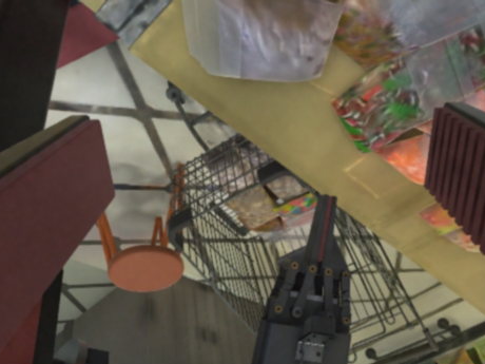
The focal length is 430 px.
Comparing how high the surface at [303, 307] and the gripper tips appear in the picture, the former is lower.
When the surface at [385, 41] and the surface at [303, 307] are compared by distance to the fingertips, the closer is the surface at [303, 307].
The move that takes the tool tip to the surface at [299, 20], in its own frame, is 4 centimeters to the right, 2 centimeters up and 38 centimeters forward.
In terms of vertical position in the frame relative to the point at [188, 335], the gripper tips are further up.
